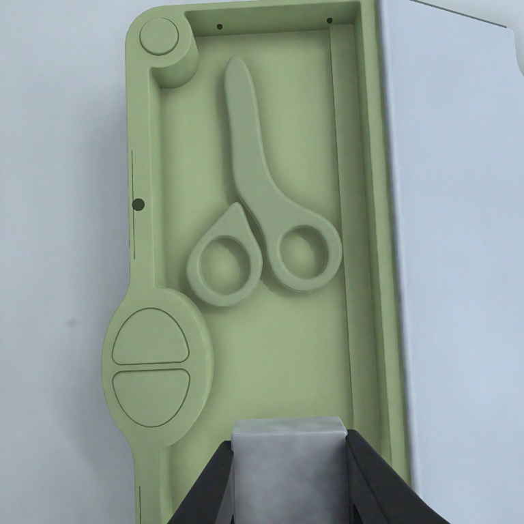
the green scissors @ 239,88 offset from fingertips: left by 1.5 cm; up by 7.4 cm; forward by 10.4 cm
